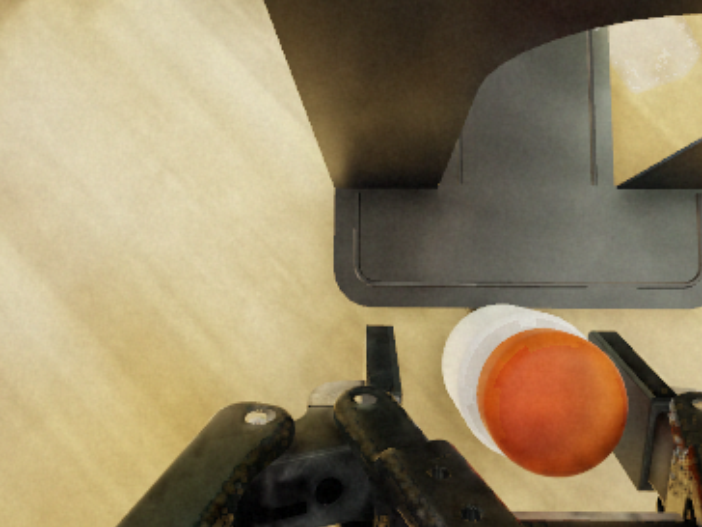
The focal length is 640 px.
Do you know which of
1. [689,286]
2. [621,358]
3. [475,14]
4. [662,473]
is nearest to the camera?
[475,14]

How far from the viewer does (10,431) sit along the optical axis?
0.651ft

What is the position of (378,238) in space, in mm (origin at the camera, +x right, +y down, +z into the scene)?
(9, -8, 194)

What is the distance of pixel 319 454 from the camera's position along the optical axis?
11.5 cm

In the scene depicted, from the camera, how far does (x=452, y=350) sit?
0.172 m

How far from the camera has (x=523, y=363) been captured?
0.128 m

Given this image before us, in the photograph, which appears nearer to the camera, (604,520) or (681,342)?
(604,520)

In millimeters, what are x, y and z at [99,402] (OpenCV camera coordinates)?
(-75, 41, 198)

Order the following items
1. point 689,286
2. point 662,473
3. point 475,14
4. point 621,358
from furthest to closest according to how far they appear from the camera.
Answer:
point 689,286
point 621,358
point 662,473
point 475,14

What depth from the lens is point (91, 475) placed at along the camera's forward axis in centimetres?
19.7

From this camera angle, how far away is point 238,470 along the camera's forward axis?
10.1 centimetres

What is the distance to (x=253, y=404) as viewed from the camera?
0.119 meters

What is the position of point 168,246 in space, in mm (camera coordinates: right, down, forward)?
(-56, -6, 199)

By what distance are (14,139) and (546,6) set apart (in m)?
0.180

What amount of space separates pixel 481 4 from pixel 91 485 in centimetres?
17.9

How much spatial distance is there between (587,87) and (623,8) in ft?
0.399

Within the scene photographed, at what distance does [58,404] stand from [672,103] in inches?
8.20

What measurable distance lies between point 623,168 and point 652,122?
0.017 meters

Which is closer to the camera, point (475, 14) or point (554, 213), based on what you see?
point (475, 14)

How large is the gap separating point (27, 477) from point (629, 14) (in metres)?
0.200

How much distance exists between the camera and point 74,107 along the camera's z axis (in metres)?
0.203

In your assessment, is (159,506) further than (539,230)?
No

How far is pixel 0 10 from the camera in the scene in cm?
20.6
